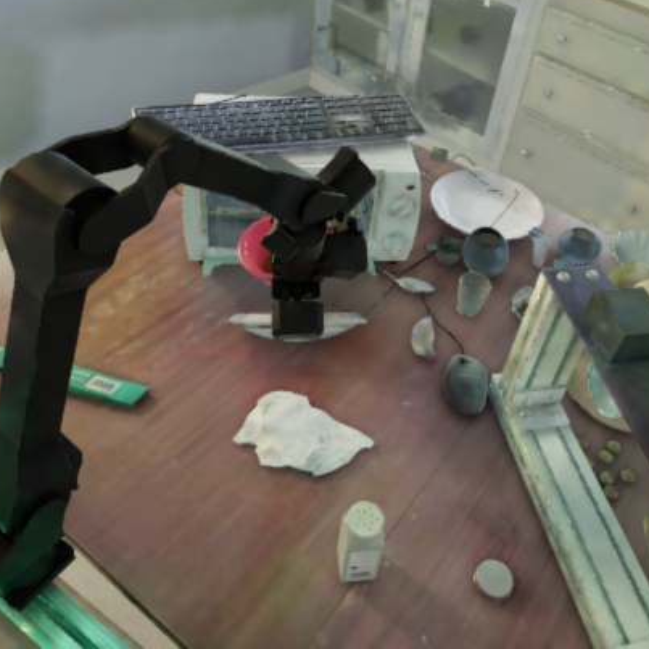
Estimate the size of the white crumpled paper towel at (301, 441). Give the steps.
Physical size ≈ 14.2 cm
Opposite edges: (253, 410), (339, 466)
Size in pixels = √((339 − 253)² + (466 − 410)²) = 103 px
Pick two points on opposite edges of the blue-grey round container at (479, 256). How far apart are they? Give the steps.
Physical size ≈ 7.8 cm
Opposite edges: (465, 240), (507, 261)
Size in pixels = √((507 − 465)² + (261 − 240)²) = 47 px
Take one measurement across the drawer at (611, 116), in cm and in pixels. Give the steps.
Physical size ≈ 18.4 cm
Opposite edges: (599, 141), (623, 93)
Size in pixels = √((623 − 599)² + (141 − 93)²) = 54 px
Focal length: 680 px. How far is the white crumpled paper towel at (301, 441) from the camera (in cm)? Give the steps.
Depth = focal length × physical size ÷ size in pixels = 680 × 14.2 ÷ 103 = 93.7 cm
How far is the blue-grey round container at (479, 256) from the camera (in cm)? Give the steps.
Depth = focal length × physical size ÷ size in pixels = 680 × 7.8 ÷ 47 = 112.9 cm
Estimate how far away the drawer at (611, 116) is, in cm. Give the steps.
Depth = focal length × physical size ÷ size in pixels = 680 × 18.4 ÷ 54 = 231.7 cm
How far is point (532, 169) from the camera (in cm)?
258.9
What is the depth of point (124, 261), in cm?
111.4
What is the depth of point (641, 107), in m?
2.193
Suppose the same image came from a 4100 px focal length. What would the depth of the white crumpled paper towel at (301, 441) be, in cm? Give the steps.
Depth = focal length × physical size ÷ size in pixels = 4100 × 14.2 ÷ 103 = 565.2 cm
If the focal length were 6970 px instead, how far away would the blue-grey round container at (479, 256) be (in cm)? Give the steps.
Depth = focal length × physical size ÷ size in pixels = 6970 × 7.8 ÷ 47 = 1156.7 cm
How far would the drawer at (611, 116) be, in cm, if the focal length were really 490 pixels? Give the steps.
Depth = focal length × physical size ÷ size in pixels = 490 × 18.4 ÷ 54 = 167.0 cm
